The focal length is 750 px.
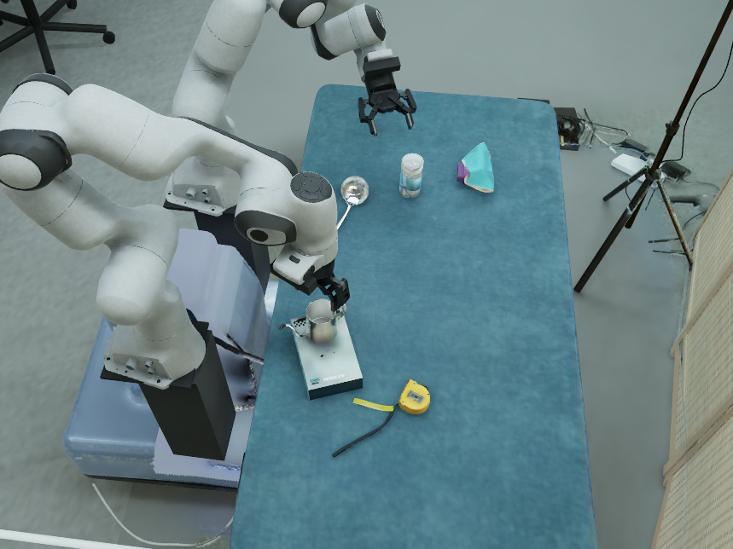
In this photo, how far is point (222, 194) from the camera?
189.3cm

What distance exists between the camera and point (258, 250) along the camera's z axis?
7.075 feet

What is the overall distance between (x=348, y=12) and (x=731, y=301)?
1339 millimetres

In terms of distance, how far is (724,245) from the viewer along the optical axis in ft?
7.890

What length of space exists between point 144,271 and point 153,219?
0.360 ft

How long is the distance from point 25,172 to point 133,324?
1.186ft

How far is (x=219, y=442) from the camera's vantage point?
192.1 centimetres

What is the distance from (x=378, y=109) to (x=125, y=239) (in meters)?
0.803

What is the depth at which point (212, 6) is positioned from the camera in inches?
59.79

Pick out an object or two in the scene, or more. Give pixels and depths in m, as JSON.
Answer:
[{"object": "metal container", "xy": [320, 324], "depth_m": 1.594}, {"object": "yellow tape measure", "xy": [415, 404], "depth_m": 1.590}, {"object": "lamp stand", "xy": [631, 214], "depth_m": 2.568}, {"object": "metal ladle", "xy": [349, 190], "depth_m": 1.968}]

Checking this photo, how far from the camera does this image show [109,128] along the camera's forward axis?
1137 mm

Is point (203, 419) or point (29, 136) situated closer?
point (29, 136)

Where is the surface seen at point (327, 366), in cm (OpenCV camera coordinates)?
(-8.5, 19.8, 162.1)

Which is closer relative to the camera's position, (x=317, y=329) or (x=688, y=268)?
(x=317, y=329)

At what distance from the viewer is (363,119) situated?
6.262ft

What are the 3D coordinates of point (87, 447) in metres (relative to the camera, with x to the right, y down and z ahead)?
(-0.758, 0.469, 2.027)

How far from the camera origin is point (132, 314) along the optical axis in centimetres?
133.7

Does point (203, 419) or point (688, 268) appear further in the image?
point (688, 268)
